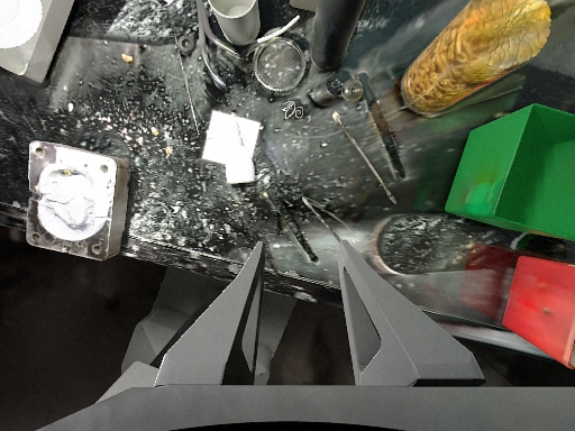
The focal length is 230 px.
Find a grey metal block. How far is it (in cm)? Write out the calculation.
Location: (78, 209)
Edges: (68, 252), (81, 149)
Span in the image = √((81 − 68)² + (252 − 149)²) = 104 px
Physical span ≈ 14.1 cm
Depth = focal length × physical span ÷ span in the image = 230 × 14.1 ÷ 104 = 31.2 cm
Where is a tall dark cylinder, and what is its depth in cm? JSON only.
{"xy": [340, 21], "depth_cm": 24.0}
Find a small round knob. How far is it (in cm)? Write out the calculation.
Location: (350, 92)
Edges: (344, 98), (360, 82)
Span in the image = √((360 − 344)² + (98 − 82)²) = 23 px
Physical span ≈ 3.1 cm
Depth = focal length × physical span ÷ span in the image = 230 × 3.1 ÷ 23 = 31.0 cm
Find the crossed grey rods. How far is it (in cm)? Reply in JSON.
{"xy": [206, 25], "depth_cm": 31.8}
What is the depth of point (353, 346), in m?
0.114
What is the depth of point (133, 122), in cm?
33.9
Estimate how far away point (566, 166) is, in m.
0.293
